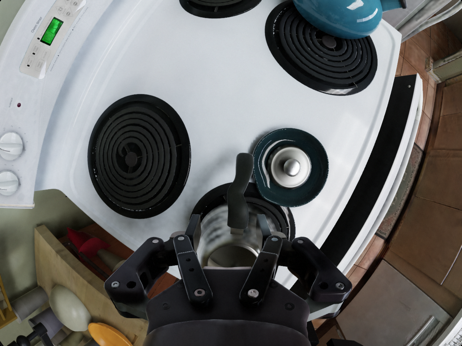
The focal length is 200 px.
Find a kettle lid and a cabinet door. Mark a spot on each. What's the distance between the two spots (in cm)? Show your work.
Kettle lid: at (289, 165), depth ≈ 29.5 cm
Cabinet door: at (428, 233), depth ≈ 77.0 cm
Difference in the image plane ≈ 123.0 cm
Depth difference = 77.0 - 29.5 = 47.5 cm
Straight-line distance = sqrt(difference in the image plane^2 + depth difference^2) = sqrt(123.0^2 + 47.5^2) = 131.9 cm
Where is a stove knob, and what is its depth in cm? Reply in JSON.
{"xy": [8, 142], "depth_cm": 17.3}
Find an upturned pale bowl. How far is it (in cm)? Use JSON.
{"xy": [70, 306], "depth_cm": 36.6}
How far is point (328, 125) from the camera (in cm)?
31.6
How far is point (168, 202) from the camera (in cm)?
34.6
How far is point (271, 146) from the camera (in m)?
0.324
